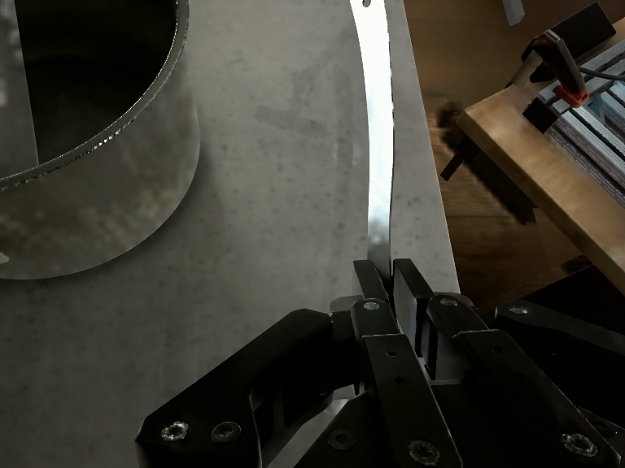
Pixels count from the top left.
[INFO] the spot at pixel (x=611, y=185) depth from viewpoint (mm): 502
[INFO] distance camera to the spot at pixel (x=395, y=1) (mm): 349
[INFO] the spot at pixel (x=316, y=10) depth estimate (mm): 333
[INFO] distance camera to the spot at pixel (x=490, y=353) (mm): 93
